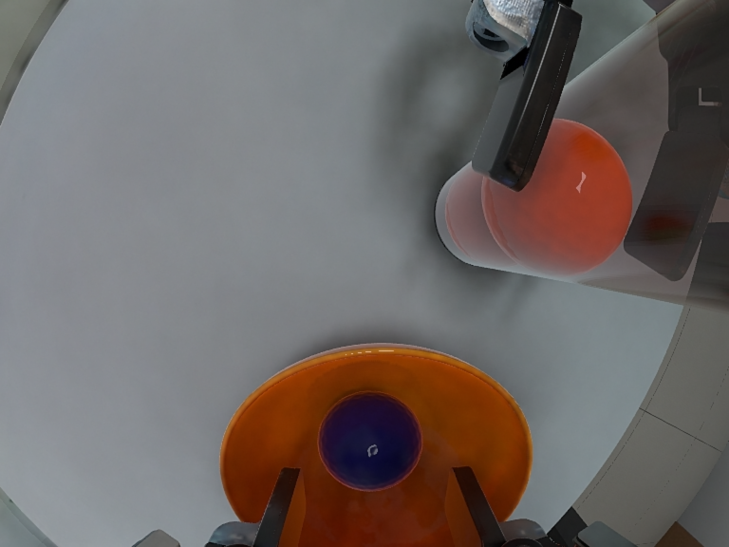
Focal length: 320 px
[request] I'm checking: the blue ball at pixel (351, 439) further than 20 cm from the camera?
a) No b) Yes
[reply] a)
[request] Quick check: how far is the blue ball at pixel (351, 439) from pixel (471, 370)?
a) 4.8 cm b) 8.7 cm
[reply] a)
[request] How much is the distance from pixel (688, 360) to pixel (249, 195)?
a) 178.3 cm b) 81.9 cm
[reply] a)
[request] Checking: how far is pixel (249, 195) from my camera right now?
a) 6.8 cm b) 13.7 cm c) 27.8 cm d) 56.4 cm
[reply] b)
